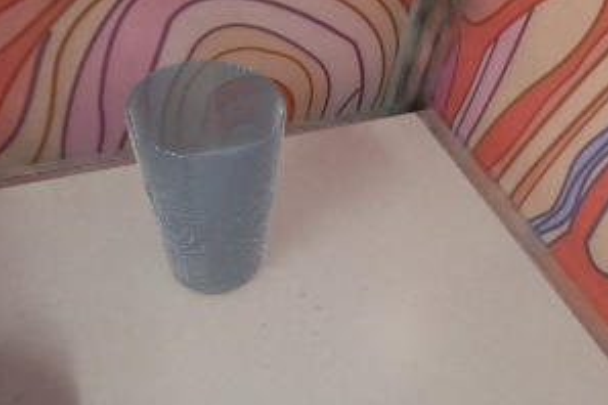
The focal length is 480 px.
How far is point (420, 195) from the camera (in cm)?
42.4
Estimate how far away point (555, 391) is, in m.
0.318
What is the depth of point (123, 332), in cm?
29.9
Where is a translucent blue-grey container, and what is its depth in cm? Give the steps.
Position in the image: (234, 129)
Endpoints: (205, 59), (205, 294)
Span in the image = 294 − 59 = 235 px
Physical span ≈ 15.2 cm
Depth = focal length × physical span / span in the image = 480 × 15.2 / 235 = 31.0 cm
